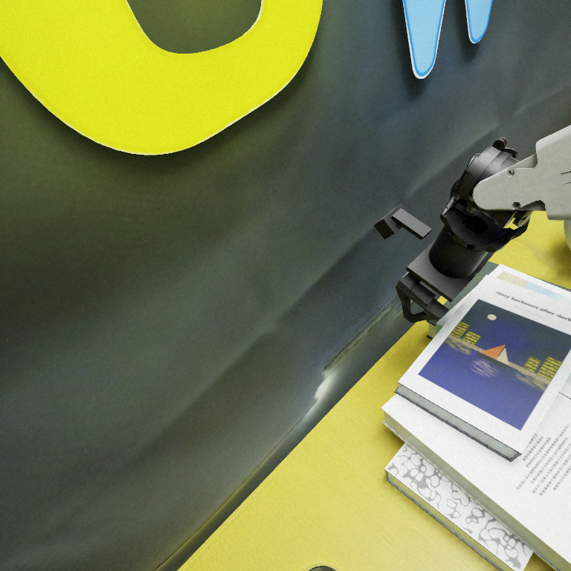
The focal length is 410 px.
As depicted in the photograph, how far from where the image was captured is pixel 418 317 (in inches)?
21.64

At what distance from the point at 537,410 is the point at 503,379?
0.047 meters

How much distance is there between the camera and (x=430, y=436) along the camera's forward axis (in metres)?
0.492

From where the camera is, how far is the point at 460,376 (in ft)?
1.672

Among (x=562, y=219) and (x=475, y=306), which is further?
(x=475, y=306)

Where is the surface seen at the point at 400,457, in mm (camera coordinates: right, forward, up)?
(144, 520, -216)

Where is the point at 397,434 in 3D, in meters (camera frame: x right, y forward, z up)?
(0.145, 0.539, -0.194)

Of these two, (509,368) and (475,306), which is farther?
(475,306)

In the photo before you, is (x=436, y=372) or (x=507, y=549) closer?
(x=507, y=549)

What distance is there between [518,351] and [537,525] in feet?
0.638

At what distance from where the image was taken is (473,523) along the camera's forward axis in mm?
451

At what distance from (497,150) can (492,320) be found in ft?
0.835

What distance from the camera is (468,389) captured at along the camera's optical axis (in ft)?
1.624

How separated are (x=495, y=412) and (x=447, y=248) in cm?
19.3

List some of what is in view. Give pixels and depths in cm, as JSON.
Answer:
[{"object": "grey patterned book", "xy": [424, 485], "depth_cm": 48.9}]

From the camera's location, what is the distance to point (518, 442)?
0.439m

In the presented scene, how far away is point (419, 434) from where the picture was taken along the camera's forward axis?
0.497 meters

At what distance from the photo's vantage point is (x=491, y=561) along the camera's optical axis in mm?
448
